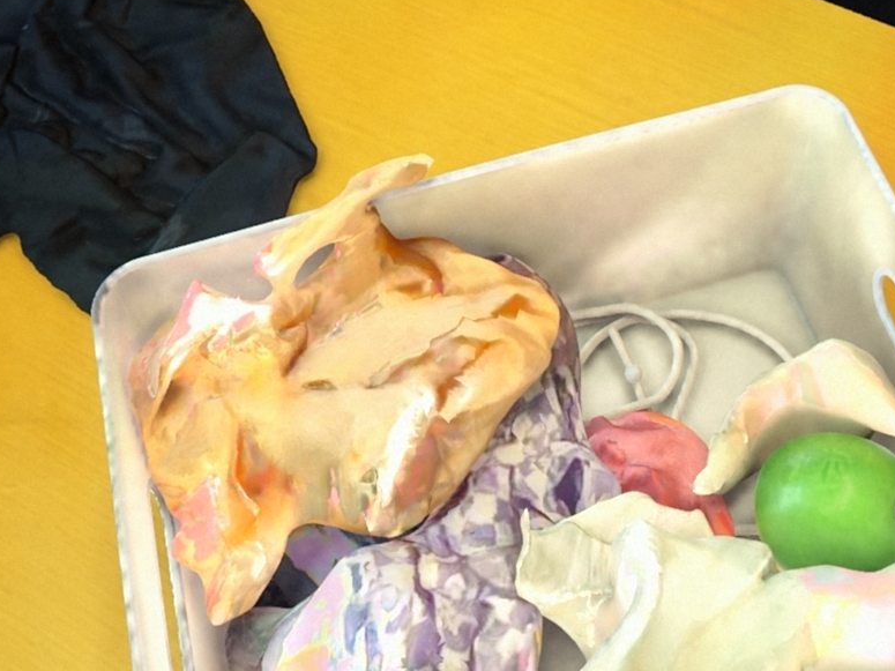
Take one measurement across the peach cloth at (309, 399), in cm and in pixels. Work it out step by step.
Actual size ~ 19.7 cm
Edge pixels: (163, 496), (506, 270)
Apparent size = sqrt((506 - 163)**2 + (496 - 270)**2) = 411 px
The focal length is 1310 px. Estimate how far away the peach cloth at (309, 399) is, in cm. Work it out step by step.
Distance = focal length * actual size / apparent size = 1310 * 19.7 / 411 = 62.8 cm
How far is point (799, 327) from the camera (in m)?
0.77
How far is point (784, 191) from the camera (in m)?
0.73
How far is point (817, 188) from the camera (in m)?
0.71
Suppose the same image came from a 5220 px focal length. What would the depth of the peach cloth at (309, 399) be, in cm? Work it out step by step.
Distance = focal length * actual size / apparent size = 5220 * 19.7 / 411 = 250.2 cm
